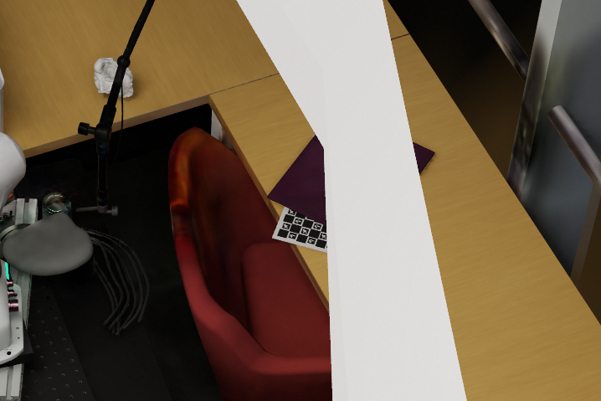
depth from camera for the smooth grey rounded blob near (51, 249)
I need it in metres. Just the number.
4.04
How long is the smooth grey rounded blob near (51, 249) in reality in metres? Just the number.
0.19
